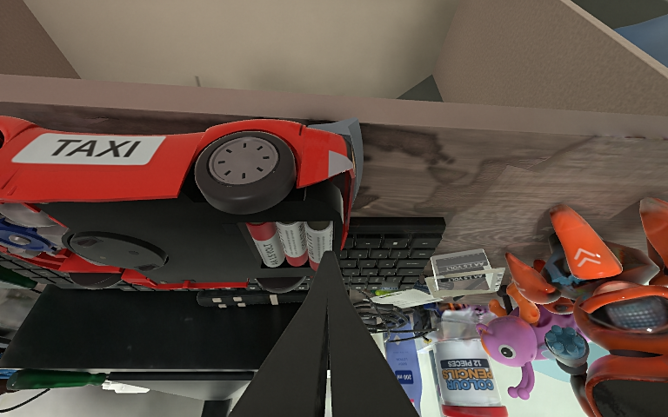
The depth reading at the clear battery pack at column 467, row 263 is 0.266 meters.
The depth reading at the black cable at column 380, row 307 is 0.403 meters.
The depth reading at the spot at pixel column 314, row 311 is 0.086 meters.
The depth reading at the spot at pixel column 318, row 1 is 0.701 meters.
